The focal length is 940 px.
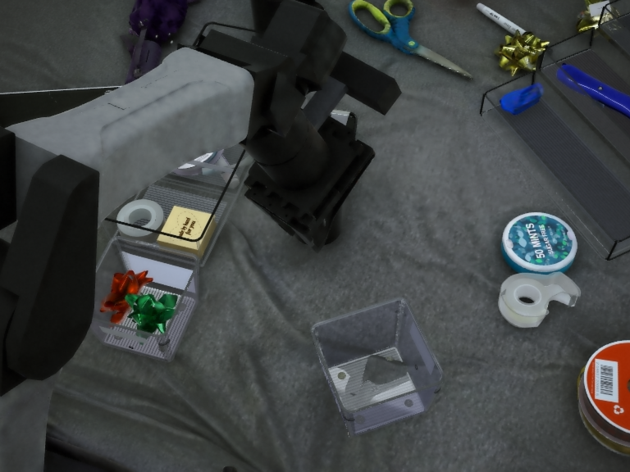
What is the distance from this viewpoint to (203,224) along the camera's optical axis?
1039 mm

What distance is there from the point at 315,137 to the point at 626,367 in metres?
0.371

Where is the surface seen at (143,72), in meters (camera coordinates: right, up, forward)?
(-0.216, 0.206, 1.179)

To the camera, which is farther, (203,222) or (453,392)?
(203,222)

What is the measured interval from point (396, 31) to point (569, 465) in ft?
2.017

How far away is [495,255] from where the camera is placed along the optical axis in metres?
1.034

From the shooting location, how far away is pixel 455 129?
1.148 meters

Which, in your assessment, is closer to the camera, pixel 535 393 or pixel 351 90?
pixel 351 90

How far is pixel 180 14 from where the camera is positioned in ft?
4.135

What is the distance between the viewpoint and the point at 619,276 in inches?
39.59

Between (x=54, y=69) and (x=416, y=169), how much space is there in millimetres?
503

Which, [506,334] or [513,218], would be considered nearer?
[506,334]

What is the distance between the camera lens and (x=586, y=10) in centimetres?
126.9

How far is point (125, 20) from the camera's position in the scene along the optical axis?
4.246ft

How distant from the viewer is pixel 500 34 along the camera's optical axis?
1.247 meters

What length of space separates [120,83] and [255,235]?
12.34 inches

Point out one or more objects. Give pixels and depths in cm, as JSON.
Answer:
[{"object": "red ribbon spool", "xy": [619, 374], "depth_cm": 89.0}, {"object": "red bow", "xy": [134, 286], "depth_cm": 96.1}, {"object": "gold bow", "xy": [530, 44], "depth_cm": 119.7}, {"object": "clear tape roll", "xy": [561, 289], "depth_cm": 97.6}, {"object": "clear stationery holder", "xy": [403, 331], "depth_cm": 93.5}]

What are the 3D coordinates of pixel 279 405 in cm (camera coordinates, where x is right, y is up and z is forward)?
(-3.5, -16.8, 93.4)
